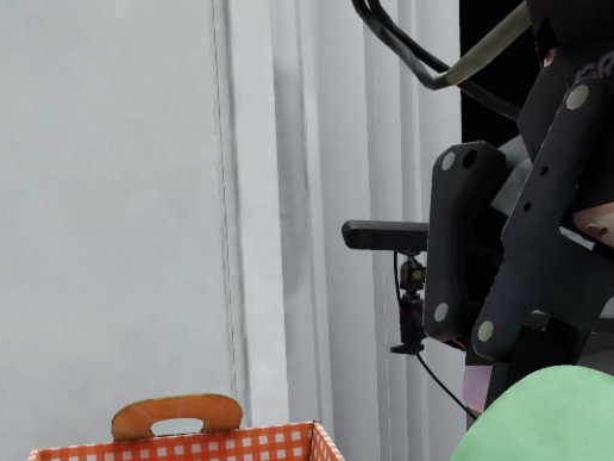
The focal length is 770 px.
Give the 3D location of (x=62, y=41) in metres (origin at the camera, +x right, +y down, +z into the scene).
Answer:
(-0.174, -0.134, 0.587)

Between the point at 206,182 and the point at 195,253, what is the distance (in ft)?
0.191

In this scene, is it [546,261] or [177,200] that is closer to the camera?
[546,261]

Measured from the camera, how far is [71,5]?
590 millimetres

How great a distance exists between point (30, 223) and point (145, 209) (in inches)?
3.41

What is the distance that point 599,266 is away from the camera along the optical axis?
0.593 ft

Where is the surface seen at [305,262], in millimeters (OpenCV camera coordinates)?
(-3, 88, 2074)

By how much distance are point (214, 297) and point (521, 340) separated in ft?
1.638

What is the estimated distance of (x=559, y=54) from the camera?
20.2 cm

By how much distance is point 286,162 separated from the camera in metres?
2.051

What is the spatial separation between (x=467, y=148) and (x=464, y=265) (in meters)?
0.032

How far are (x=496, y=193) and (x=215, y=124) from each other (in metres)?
0.470

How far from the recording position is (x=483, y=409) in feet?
0.577

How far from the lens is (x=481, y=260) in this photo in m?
0.208

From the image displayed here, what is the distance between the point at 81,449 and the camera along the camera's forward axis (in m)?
0.473

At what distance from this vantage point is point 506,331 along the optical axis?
0.174 m

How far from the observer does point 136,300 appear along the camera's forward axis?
623 mm

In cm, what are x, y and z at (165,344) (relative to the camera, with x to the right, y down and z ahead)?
(-11.5, 9.4, 63.7)
